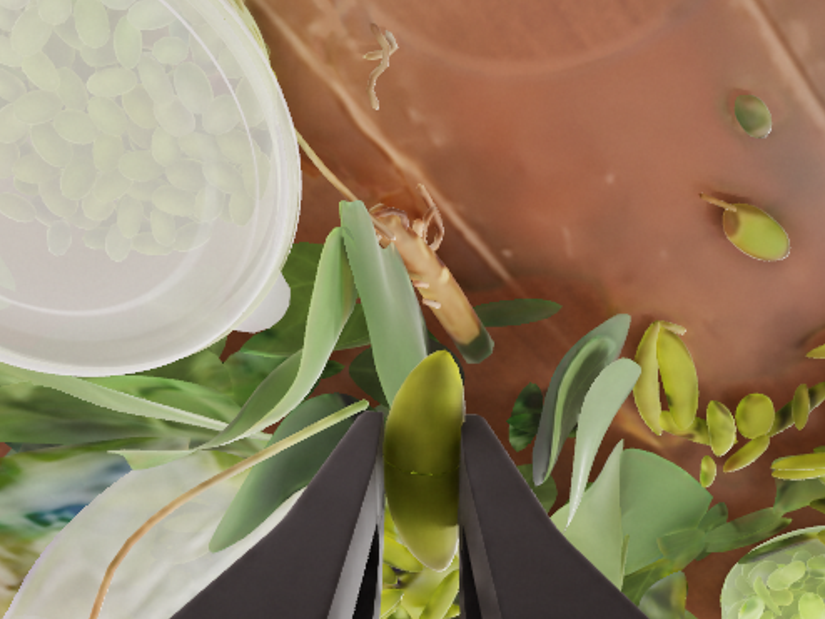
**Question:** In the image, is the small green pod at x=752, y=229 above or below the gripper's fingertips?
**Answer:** above

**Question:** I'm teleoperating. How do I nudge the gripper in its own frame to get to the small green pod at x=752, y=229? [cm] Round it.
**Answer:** right by 10 cm / down by 4 cm / forward by 14 cm

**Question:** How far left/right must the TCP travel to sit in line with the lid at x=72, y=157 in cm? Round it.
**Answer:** left by 8 cm

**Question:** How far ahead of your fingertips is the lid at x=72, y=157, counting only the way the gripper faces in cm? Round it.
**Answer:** 8 cm

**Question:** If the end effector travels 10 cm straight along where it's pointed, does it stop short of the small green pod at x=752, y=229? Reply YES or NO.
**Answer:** YES

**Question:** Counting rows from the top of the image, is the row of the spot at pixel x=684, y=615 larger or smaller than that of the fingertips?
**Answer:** larger

